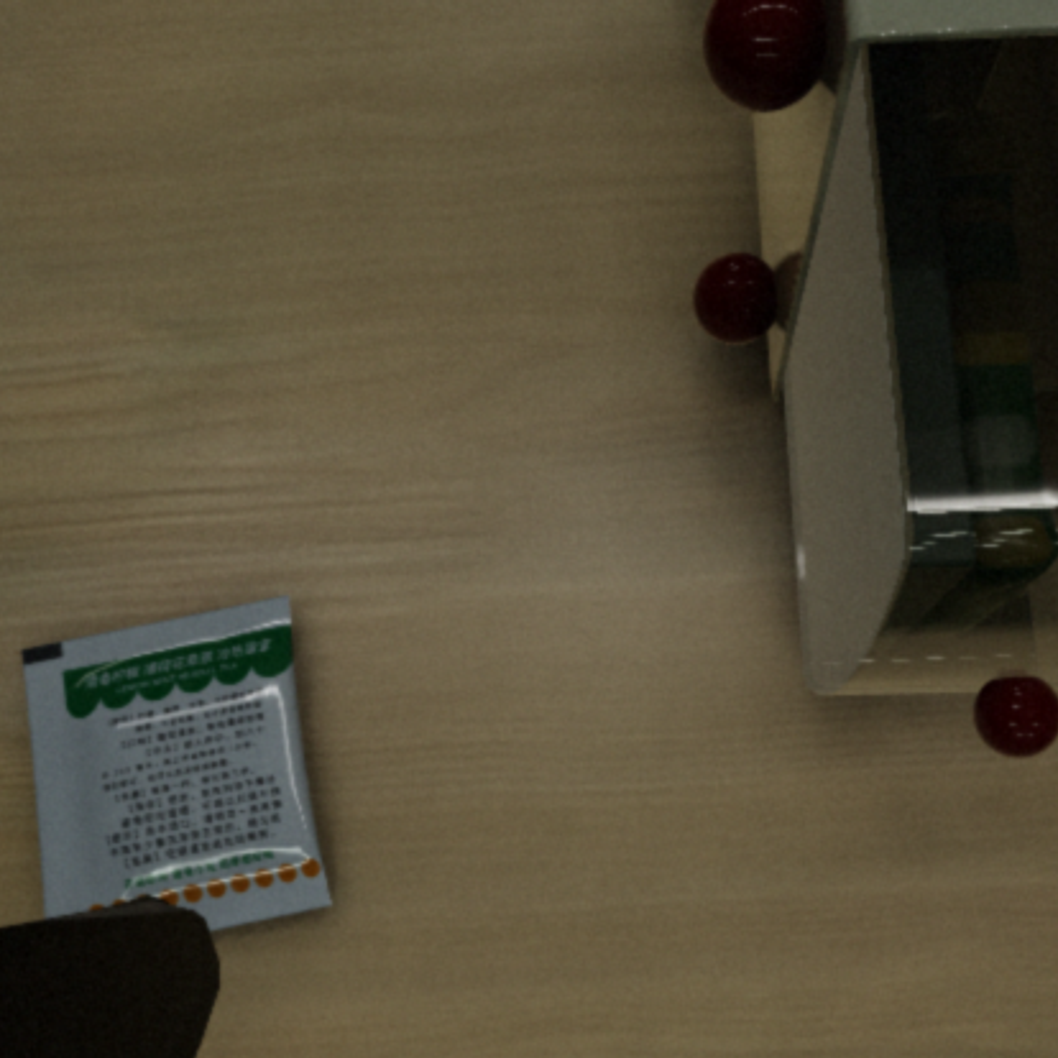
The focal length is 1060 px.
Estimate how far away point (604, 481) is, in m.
0.28
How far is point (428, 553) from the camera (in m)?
0.28
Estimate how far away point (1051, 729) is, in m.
0.20
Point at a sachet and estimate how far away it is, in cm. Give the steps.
Pixel: (185, 747)
Opposite edges: (36, 793), (303, 755)
Size in pixels = √((303 − 36)² + (793 − 755)²) = 270 px
Physical size ≈ 6.8 cm
Distance from the camera = focal length × physical size / size in pixels = 1060 × 6.8 / 270 = 26.7 cm
